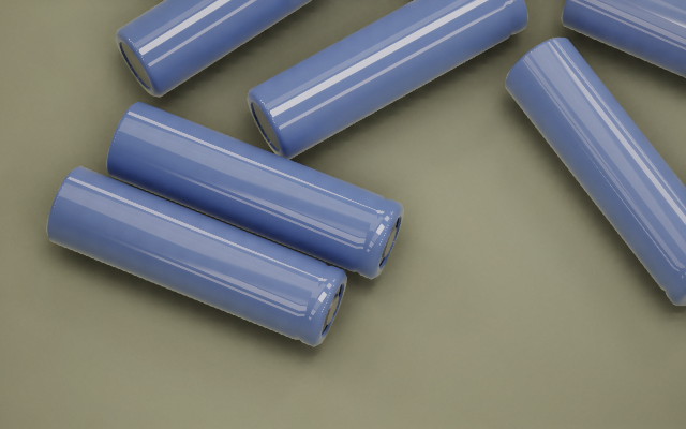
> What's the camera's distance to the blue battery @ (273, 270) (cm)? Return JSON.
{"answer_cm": 56}
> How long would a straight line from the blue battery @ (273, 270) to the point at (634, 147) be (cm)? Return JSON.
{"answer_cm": 8}
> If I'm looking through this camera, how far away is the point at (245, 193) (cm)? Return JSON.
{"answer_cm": 57}
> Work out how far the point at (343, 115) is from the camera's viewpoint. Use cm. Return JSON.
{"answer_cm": 58}
